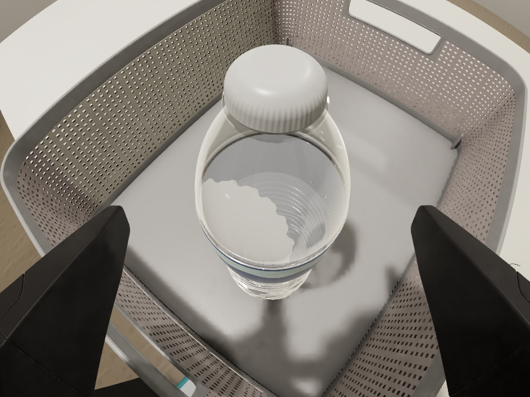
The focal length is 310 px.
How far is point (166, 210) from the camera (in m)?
0.274
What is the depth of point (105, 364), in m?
0.875
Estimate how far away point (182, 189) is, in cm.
28.4
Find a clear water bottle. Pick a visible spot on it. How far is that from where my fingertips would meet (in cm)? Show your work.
Where the fingertips would meet: pixel (271, 221), depth ≈ 8.5 cm
Clear water bottle: pixel (247, 200), depth ≈ 8.6 cm
Ahead = object depth - fingertip depth = 8.6 - 8.5 = 0.1 cm
Right of the fingertips ≈ -0.7 cm
Down from the fingertips ≈ -0.6 cm
Distance = √(ahead² + right² + down²) = √(0.1² + (-0.7)² + (-0.6)²) = 0.9 cm
